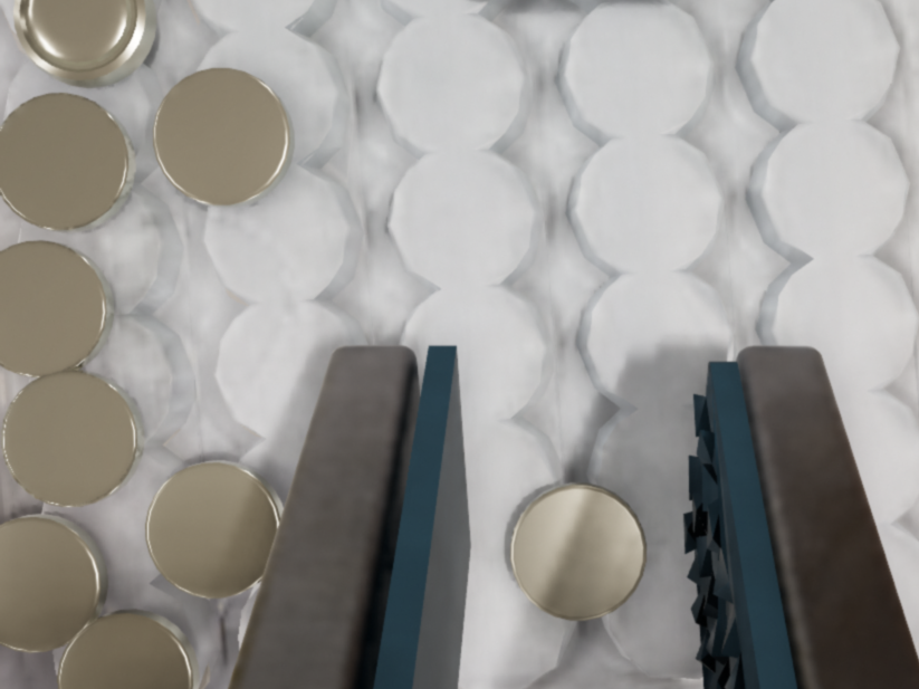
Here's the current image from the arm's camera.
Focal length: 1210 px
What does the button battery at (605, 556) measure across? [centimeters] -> Roughly 1.1 centimetres.
